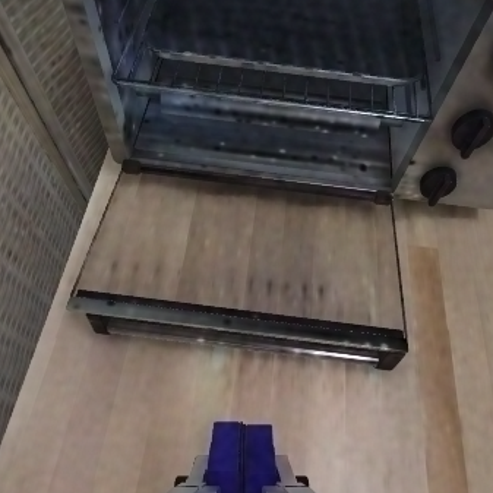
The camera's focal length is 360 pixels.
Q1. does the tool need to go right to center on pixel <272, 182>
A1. yes

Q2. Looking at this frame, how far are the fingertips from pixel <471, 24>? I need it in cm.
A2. about 33.2 cm

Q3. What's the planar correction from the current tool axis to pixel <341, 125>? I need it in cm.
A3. right: 9.8 cm, up: 20.6 cm

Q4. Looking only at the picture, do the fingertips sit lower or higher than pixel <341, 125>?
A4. lower

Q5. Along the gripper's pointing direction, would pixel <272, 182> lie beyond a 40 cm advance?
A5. no

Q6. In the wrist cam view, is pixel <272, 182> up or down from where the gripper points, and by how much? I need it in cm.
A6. up: 15.1 cm

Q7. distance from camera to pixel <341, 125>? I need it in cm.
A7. about 37.0 cm

